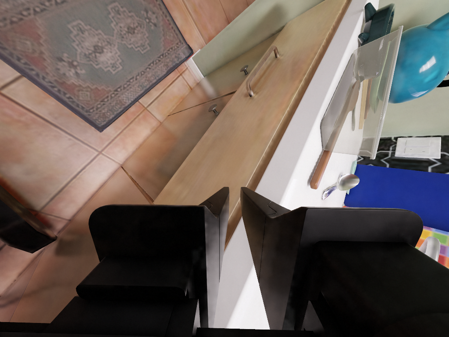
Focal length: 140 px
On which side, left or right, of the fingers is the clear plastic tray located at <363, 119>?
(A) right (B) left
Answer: (A) right
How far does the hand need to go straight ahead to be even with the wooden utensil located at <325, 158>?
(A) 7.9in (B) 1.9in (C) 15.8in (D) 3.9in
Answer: (D) 3.9in
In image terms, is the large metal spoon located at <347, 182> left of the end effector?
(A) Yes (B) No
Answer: (B) No
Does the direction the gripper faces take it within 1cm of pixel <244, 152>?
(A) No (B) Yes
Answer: (A) No
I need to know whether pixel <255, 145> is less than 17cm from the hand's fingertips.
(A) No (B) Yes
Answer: (B) Yes
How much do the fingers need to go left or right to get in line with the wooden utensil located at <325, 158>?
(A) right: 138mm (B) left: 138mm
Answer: (A) right: 138mm
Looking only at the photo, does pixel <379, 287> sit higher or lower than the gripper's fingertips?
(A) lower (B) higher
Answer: (A) lower
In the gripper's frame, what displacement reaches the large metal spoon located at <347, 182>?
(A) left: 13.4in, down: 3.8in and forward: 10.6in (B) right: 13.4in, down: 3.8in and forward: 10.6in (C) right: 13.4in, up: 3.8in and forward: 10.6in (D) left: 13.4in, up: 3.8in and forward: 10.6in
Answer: (B) right: 13.4in, down: 3.8in and forward: 10.6in
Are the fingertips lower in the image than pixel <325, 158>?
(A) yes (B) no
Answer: (A) yes
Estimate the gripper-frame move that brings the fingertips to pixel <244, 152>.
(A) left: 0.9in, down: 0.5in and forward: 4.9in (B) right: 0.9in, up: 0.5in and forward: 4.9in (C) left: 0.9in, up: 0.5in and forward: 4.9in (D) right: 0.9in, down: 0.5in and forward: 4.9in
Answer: (B) right: 0.9in, up: 0.5in and forward: 4.9in
